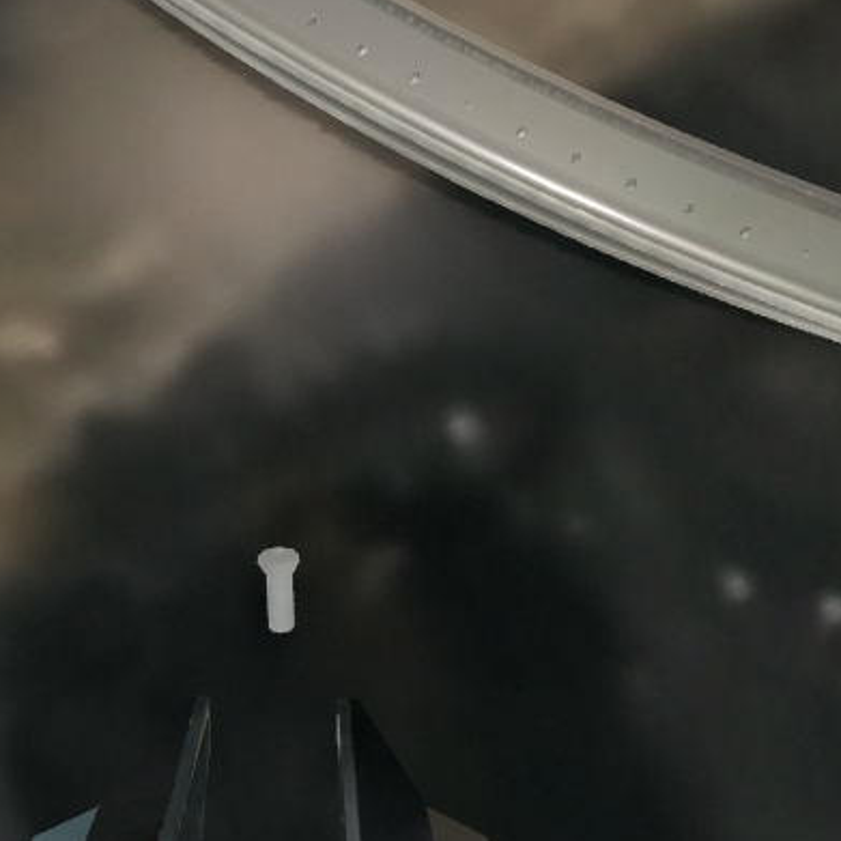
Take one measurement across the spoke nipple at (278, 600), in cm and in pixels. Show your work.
True size ≈ 1.3 cm
Endpoints: (278, 546), (278, 631)
Apparent size = 631 − 546 = 85 px
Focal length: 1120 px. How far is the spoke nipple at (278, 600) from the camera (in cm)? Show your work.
Depth = focal length × true size ÷ apparent size = 1120 × 1.3 ÷ 85 = 17.1 cm
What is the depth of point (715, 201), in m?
0.094
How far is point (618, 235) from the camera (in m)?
0.094
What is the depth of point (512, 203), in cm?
12.2
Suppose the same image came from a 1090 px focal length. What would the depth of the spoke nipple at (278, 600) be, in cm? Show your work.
Depth = focal length × true size ÷ apparent size = 1090 × 1.3 ÷ 85 = 16.7 cm
